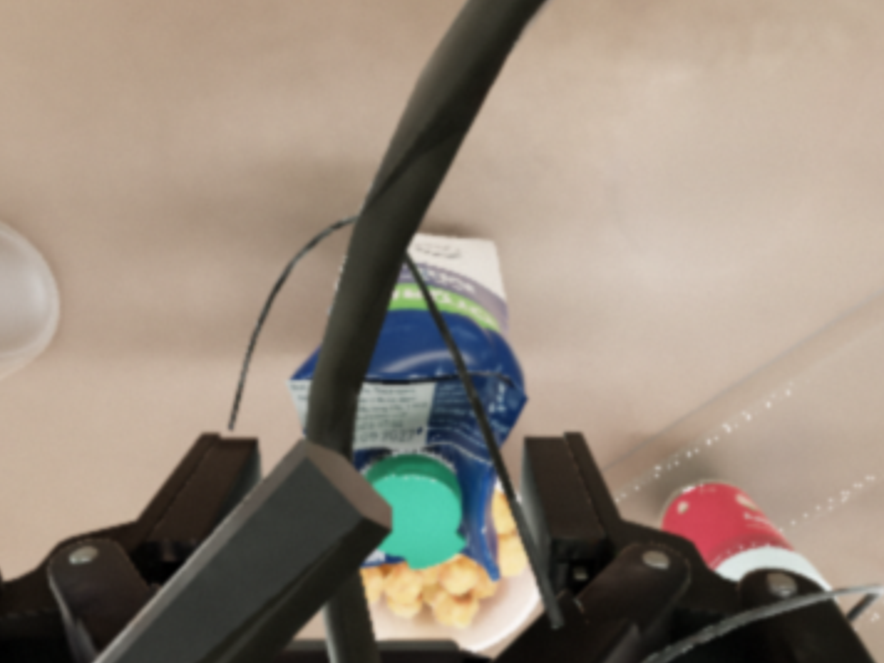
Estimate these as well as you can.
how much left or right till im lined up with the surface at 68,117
17.2 centimeters left

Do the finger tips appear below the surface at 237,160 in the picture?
yes

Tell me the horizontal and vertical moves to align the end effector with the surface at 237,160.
8.9 centimeters left / 7.0 centimeters up

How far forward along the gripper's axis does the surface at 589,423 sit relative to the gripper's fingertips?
18.8 centimeters

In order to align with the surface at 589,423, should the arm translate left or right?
right

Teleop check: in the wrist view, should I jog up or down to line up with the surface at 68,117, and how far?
9.0 centimeters up

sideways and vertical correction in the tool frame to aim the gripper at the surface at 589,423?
10.2 centimeters right / 7.7 centimeters down

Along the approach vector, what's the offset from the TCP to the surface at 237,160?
18.8 centimeters

